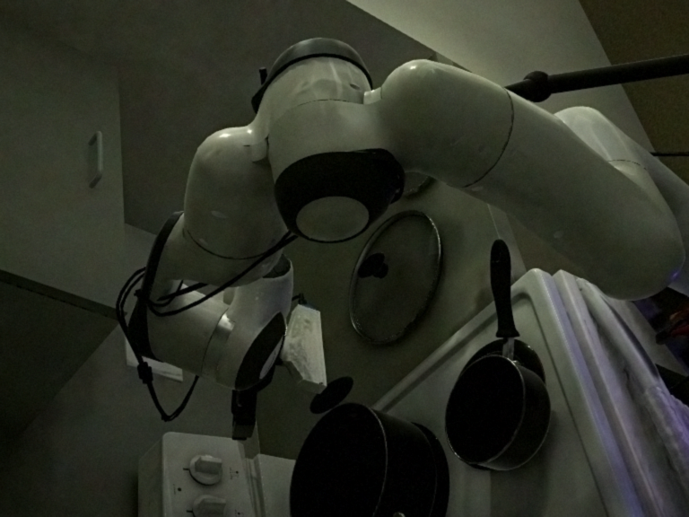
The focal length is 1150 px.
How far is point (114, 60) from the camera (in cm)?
194.9
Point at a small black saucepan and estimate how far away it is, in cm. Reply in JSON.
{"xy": [498, 409], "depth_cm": 159.8}
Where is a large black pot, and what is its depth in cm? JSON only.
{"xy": [307, 489], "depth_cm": 176.3}
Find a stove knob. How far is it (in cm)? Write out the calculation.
Location: (204, 464)
Endpoints: (189, 469), (222, 469)
Apparent size = 222 - 189 = 33 px
Physical size ≈ 5.2 cm
Distance = focal length * physical size / apparent size = 1150 * 5.2 / 33 = 181.2 cm
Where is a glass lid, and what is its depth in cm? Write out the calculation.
Location: (394, 262)
Endpoints: (364, 339), (427, 214)
Apparent size = sqrt((427 - 364)^2 + (339 - 214)^2) = 140 px
Physical size ≈ 23.1 cm
Distance = focal length * physical size / apparent size = 1150 * 23.1 / 140 = 189.8 cm
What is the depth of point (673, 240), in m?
1.148
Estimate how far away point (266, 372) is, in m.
1.430
